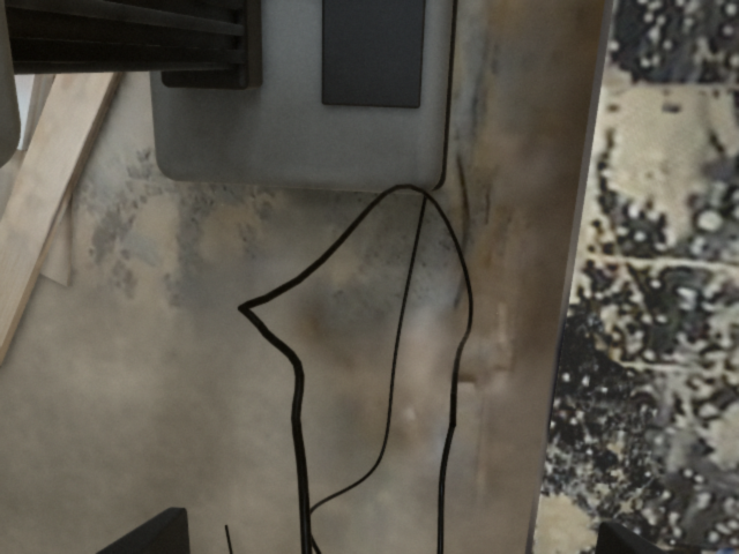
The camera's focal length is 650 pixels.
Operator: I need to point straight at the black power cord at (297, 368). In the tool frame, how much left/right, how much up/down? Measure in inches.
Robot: Left by 2.7 in, down by 6.1 in.
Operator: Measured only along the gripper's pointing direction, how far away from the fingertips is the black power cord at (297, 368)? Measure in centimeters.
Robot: Approx. 37.2 cm.
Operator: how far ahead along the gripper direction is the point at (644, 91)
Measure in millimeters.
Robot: Approx. 192 mm.
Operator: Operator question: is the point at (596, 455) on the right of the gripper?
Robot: Yep.
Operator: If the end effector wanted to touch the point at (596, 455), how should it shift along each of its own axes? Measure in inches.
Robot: Right by 4.2 in, down by 4.3 in, forward by 7.5 in.
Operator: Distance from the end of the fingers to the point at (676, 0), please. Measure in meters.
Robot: Approx. 0.245 m.
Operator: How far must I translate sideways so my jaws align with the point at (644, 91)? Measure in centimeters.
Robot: Right by 10.7 cm.
